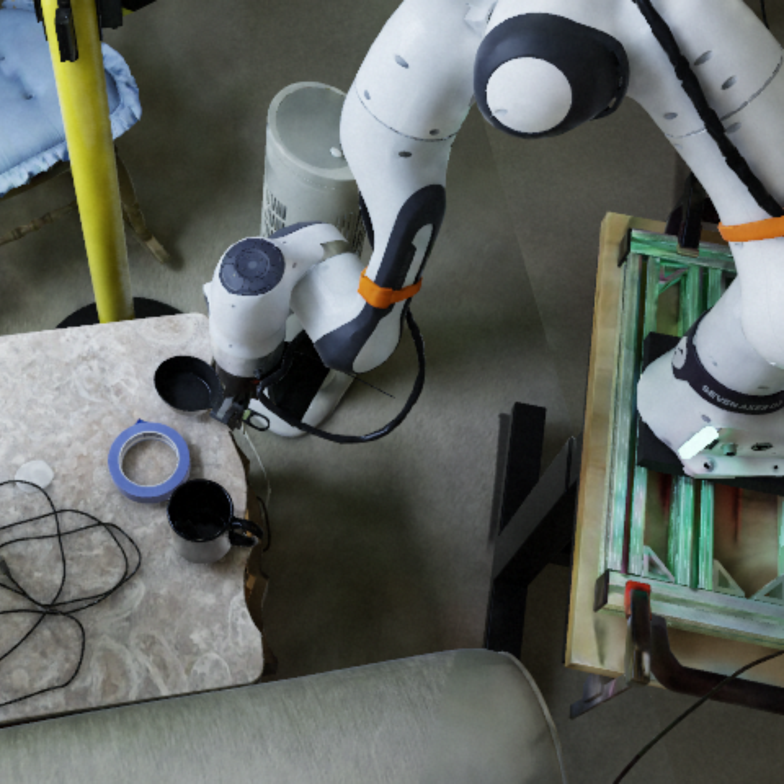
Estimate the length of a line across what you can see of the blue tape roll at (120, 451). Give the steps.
Physical span: about 11.0 cm
Edges: (119, 491), (177, 433)
Span in the image = sqrt((177 - 119)^2 + (491 - 433)^2) = 82 px
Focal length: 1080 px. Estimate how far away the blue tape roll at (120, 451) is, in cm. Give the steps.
Depth = focal length * physical span / span in the image = 1080 * 11.0 / 82 = 144.9 cm
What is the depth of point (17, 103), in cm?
185.3
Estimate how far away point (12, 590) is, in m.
1.361
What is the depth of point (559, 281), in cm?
224.7
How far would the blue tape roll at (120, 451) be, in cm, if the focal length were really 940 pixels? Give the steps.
Depth = focal length * physical span / span in the image = 940 * 11.0 / 82 = 126.1 cm
